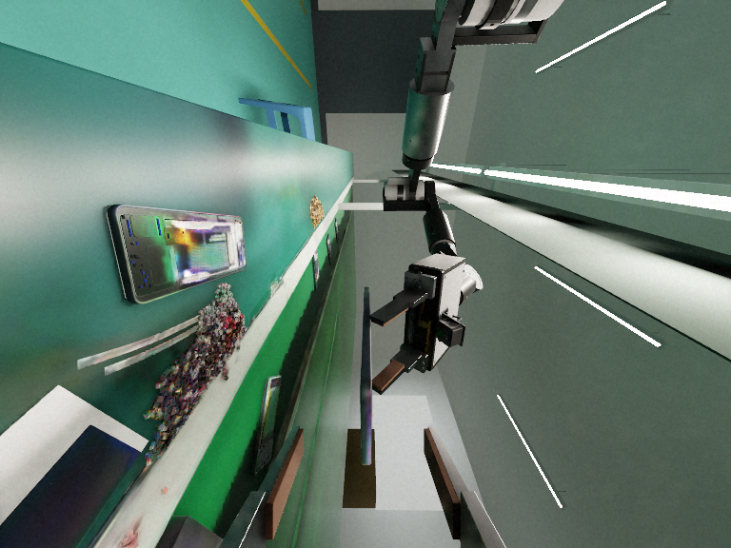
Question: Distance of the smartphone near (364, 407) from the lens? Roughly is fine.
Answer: 14 centimeters

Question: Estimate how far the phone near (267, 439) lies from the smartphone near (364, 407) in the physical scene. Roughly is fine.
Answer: 46 centimeters

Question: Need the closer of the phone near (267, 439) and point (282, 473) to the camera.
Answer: point (282, 473)

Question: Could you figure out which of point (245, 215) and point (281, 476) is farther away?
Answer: point (245, 215)

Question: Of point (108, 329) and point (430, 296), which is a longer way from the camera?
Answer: point (430, 296)

